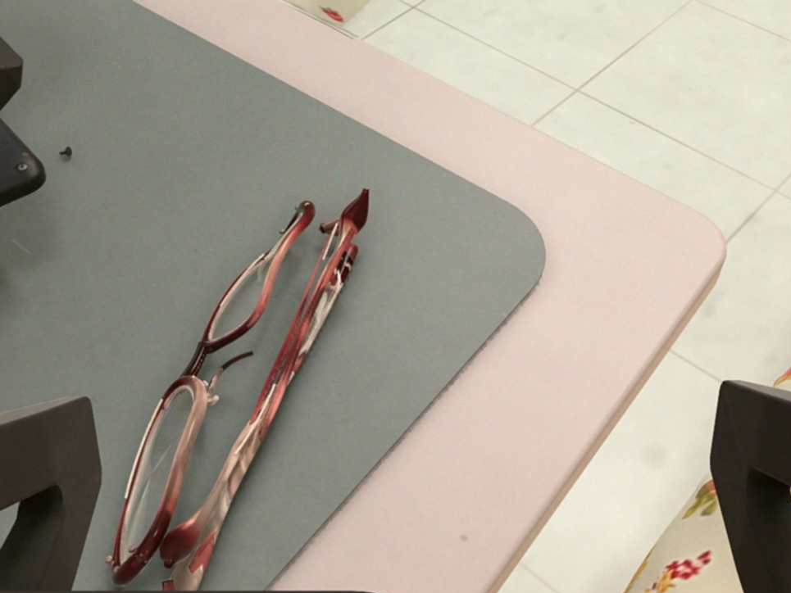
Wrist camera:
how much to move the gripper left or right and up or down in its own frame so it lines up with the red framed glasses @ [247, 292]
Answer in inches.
Move the gripper 2.0 in left and 1.6 in down.
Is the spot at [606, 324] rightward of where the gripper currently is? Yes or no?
Yes.
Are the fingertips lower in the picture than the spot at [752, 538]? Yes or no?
No.
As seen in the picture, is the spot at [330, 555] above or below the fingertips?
In the picture, the spot at [330, 555] is below the fingertips.
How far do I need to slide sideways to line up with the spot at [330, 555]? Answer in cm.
Estimate: 2.1 cm left.
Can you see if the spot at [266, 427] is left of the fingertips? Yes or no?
Yes.
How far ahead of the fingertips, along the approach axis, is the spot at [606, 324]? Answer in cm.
Around 16.1 cm to go.
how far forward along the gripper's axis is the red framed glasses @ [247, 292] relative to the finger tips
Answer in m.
0.150 m from the fingertips.
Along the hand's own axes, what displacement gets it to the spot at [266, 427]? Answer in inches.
The hand-frame displacement from the fingertips to the spot at [266, 427] is 1.6 in left, 2.6 in down and 4.5 in forward.
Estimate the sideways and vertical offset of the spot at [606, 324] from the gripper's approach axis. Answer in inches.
To line the gripper up with the spot at [606, 324] in its own frame, it should move 2.4 in right and 2.2 in down.
